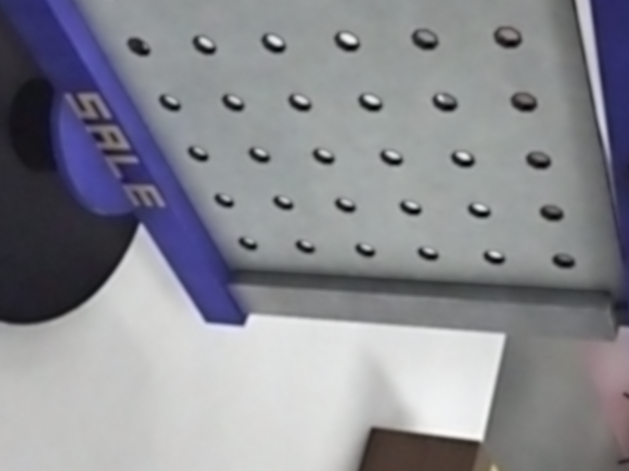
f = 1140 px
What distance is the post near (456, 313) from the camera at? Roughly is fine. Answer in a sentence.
The camera is separated from the post near (456, 313) by 42 centimetres.
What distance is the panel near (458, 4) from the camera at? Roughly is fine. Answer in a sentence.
The camera is separated from the panel near (458, 4) by 32 centimetres.
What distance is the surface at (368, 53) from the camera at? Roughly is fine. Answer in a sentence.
The camera is separated from the surface at (368, 53) by 34 centimetres.
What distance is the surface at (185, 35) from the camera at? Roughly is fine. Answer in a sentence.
The camera is separated from the surface at (185, 35) by 36 centimetres.
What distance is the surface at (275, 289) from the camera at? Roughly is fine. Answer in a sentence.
The camera is separated from the surface at (275, 289) by 45 centimetres.
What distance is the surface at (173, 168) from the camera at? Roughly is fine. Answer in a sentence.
The camera is separated from the surface at (173, 168) by 42 centimetres.
